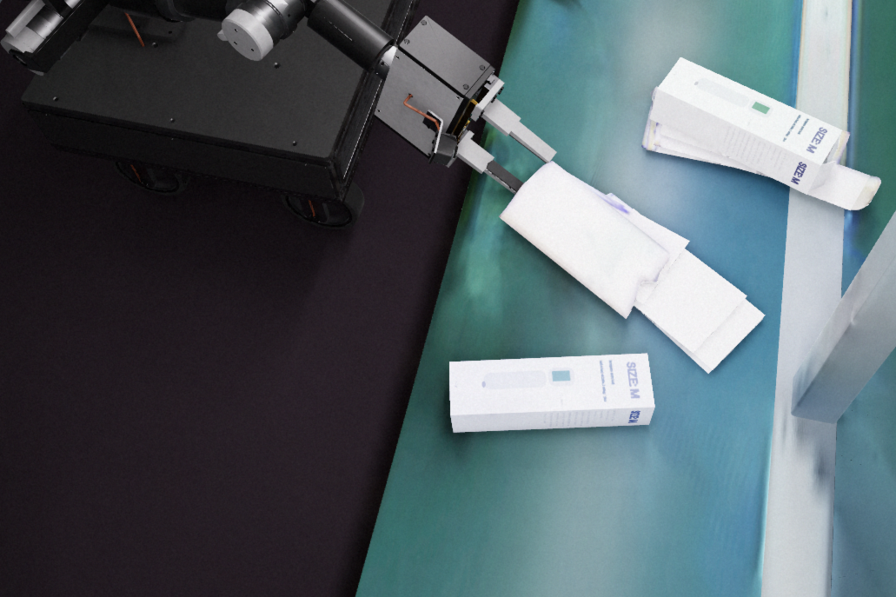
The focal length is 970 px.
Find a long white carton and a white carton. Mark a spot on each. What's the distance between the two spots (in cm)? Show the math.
Long white carton: at (532, 383), depth ≈ 84.1 cm
White carton: at (733, 106), depth ≈ 95.9 cm
Gap across the image ≈ 33.0 cm
Depth gap = 95.9 - 84.1 = 11.8 cm
Distance = √(gap across the image² + depth gap²) = √(33.0² + 11.8²) = 35.0 cm
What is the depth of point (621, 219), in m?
0.949
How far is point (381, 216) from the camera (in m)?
1.865
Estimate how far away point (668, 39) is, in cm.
109.6
